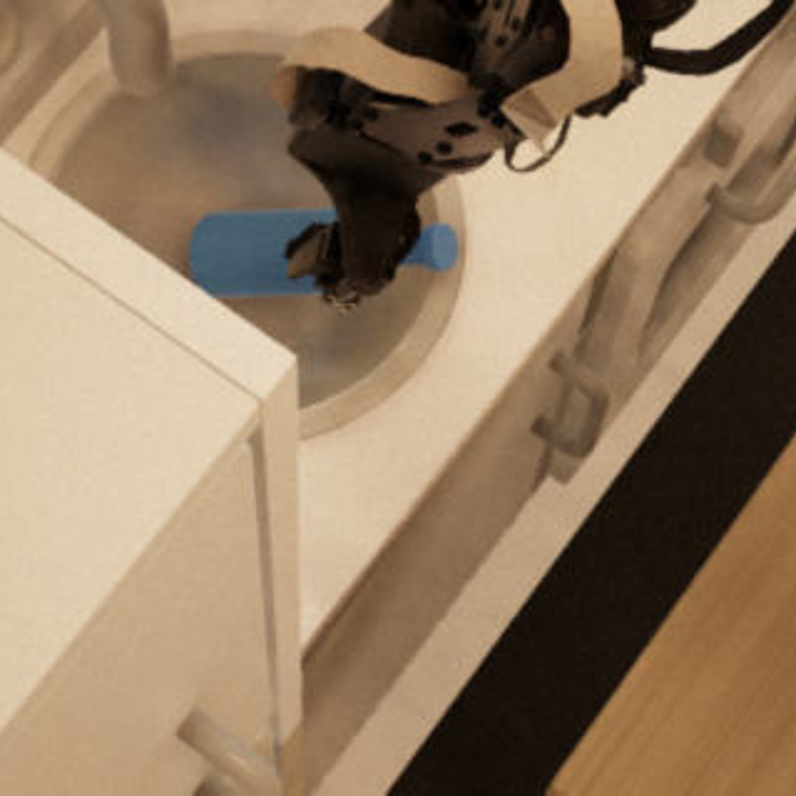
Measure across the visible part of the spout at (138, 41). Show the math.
Real span ≈ 2.0 cm
Opposite edges: (109, 51), (168, 33)
Span in the image = √((168 − 109)² + (51 − 33)²) = 62 px
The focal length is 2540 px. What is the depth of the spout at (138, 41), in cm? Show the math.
Distance from the camera = focal length × real span / span in the image = 2540 × 2.0 / 62 = 81.9 cm
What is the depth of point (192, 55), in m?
0.927
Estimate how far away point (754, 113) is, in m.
1.057
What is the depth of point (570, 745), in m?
1.360
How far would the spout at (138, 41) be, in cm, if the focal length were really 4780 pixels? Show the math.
Distance from the camera = focal length × real span / span in the image = 4780 × 2.0 / 62 = 154.2 cm
